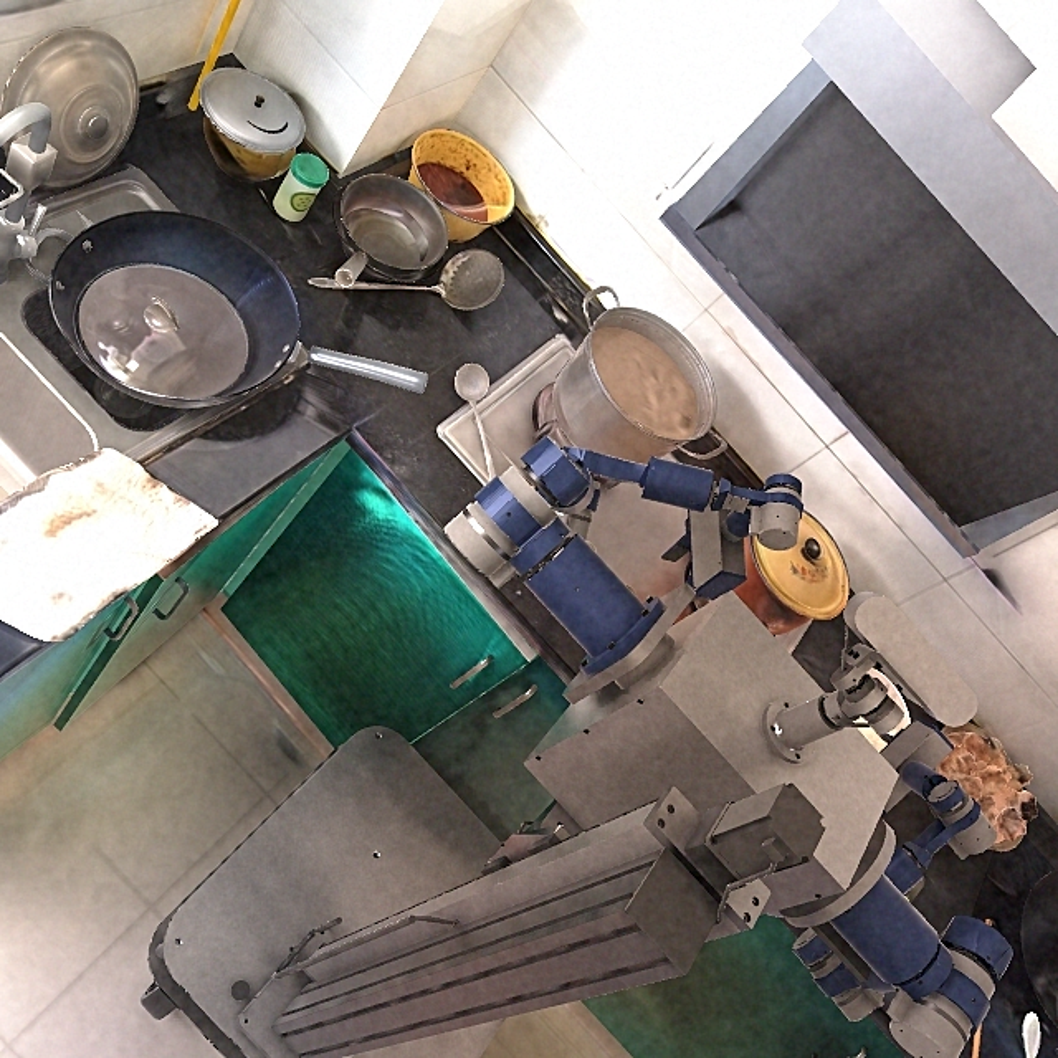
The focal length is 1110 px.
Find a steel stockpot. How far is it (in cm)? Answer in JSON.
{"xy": [605, 384], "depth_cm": 181.7}
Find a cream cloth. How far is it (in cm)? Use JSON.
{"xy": [93, 528], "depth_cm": 142.0}
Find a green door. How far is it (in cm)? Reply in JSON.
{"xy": [376, 582], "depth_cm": 188.7}
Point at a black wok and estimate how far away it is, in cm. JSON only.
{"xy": [280, 331], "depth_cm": 166.2}
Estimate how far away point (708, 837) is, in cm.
101.3
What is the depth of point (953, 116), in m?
1.335
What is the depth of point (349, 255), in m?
1.854
